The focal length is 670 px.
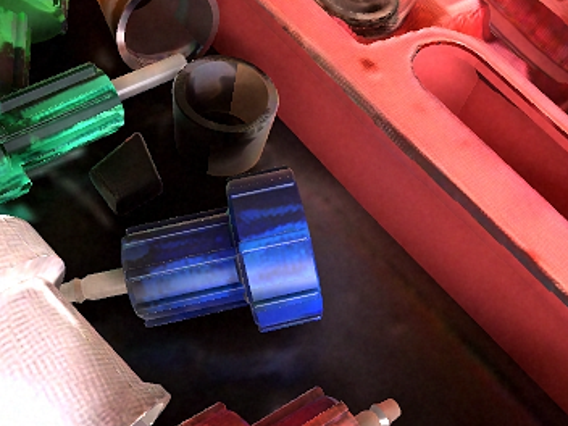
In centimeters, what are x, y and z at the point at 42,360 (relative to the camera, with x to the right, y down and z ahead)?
(-6.3, 3.9, 18.0)

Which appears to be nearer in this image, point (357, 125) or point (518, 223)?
point (518, 223)

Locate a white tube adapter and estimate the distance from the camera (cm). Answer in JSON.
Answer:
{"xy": [8, 286], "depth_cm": 18.7}

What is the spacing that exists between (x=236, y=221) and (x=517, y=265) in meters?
0.093

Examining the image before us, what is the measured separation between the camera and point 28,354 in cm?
18.0

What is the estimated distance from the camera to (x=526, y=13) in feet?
1.032

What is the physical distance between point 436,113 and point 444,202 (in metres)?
0.035

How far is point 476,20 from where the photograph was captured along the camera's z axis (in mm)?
298

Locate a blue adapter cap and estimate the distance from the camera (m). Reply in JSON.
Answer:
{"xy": [268, 239], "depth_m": 0.202}

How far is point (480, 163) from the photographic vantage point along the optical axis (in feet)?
0.761

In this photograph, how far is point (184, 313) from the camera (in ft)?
0.734

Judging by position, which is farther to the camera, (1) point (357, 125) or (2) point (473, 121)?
(2) point (473, 121)

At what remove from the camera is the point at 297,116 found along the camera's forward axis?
0.927 ft

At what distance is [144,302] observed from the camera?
0.214m

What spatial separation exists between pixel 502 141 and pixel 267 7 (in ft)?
0.385

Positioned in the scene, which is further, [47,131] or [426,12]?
[426,12]

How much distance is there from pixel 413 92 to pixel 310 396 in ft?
0.383

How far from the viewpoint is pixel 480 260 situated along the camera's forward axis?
23.4cm

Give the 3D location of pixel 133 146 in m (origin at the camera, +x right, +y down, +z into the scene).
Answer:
(-0.056, -0.025, 0.258)
